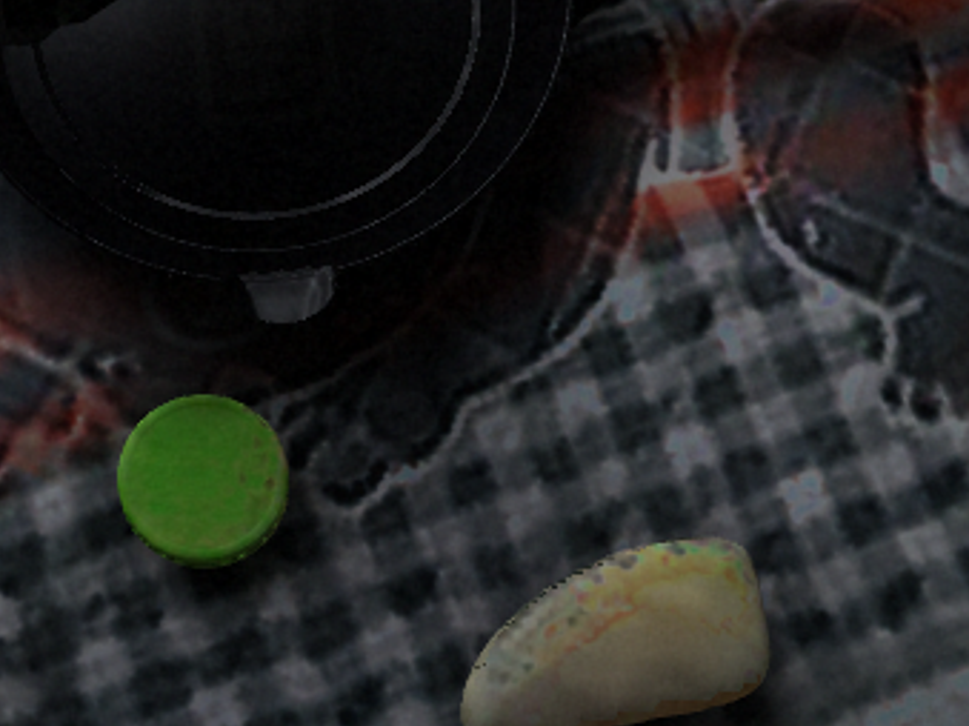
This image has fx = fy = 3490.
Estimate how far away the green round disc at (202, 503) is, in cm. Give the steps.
Actual size: about 4.1 cm
Edges: (202, 394), (202, 568)
Size in pixels = 568 - 394 = 174 px
Distance = focal length * actual size / size in pixels = 3490 * 4.1 / 174 = 82.2 cm
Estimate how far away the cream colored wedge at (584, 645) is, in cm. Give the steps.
Actual size: about 6.7 cm
Edges: (471, 670), (763, 607)
Size in pixels = sqrt((763 - 471)^2 + (670 - 607)^2) = 299 px
Distance = focal length * actual size / size in pixels = 3490 * 6.7 / 299 = 78.2 cm
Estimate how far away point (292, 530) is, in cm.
80.6
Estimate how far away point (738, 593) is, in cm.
78.1
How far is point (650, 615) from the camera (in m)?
0.78
